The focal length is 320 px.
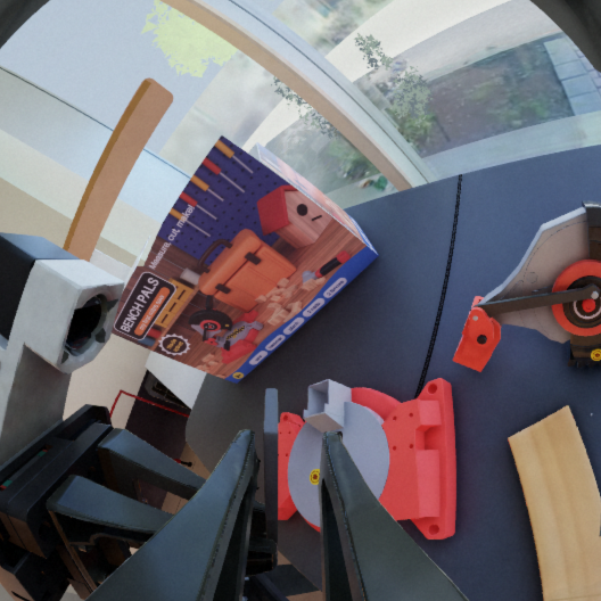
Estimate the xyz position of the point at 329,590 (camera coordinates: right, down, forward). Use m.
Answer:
(0.009, 0.080, 0.062)

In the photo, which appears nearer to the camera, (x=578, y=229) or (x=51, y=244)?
(x=51, y=244)

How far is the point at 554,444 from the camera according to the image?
0.185m

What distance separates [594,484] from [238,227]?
490 mm

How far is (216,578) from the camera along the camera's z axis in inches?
1.61

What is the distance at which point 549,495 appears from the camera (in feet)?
0.546

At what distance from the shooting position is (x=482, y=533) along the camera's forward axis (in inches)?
7.94

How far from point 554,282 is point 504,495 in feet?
0.620

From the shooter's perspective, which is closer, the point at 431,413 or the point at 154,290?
the point at 431,413

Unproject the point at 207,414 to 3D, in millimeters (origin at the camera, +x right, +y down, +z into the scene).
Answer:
(-216, 269, 690)

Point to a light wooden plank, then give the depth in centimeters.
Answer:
(560, 487), 16.2 centimeters

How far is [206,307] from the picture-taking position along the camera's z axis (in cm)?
50.8

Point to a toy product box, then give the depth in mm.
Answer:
(248, 264), 468 mm

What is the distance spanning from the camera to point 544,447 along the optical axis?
7.51 inches

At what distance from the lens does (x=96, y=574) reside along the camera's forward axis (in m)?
0.067

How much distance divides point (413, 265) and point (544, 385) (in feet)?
0.809

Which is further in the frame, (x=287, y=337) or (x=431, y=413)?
(x=287, y=337)

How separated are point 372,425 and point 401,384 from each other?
0.072 m

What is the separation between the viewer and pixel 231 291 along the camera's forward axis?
49.5 cm
